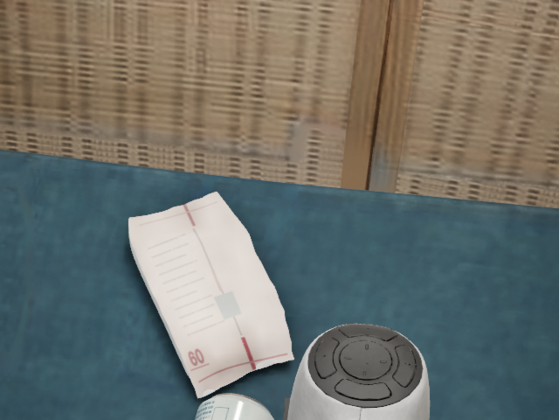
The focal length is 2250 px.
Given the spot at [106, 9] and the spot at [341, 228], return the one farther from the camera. the spot at [106, 9]
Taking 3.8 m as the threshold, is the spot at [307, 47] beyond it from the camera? no
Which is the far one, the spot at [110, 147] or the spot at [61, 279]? the spot at [110, 147]
